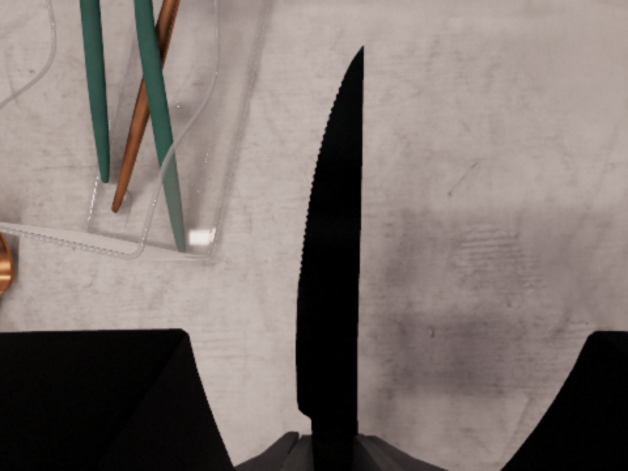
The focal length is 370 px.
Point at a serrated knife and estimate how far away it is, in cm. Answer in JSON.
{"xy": [327, 318], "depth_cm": 11.2}
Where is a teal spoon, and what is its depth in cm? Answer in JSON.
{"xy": [149, 49], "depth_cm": 15.8}
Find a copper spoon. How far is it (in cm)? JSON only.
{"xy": [138, 123], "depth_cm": 17.6}
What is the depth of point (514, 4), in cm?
18.9
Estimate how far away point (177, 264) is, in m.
0.20
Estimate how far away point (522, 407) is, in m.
0.17
